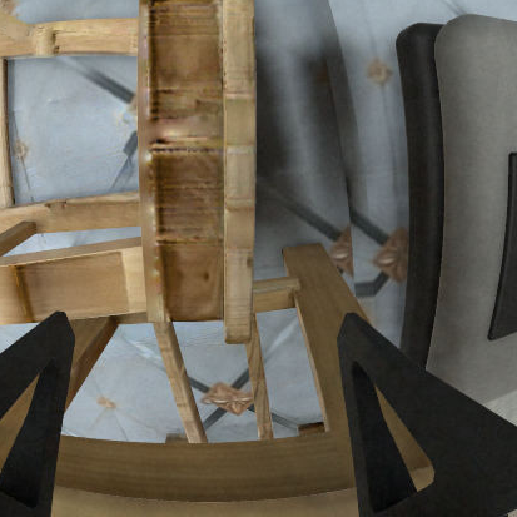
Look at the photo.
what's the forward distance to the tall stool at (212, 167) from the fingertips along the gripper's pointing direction About 12.8 centimeters
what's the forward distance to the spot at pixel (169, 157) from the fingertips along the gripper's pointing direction About 13.0 centimeters
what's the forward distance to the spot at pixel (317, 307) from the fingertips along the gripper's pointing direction About 16.0 centimeters
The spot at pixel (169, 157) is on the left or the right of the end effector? Left
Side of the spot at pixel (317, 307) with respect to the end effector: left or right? Right
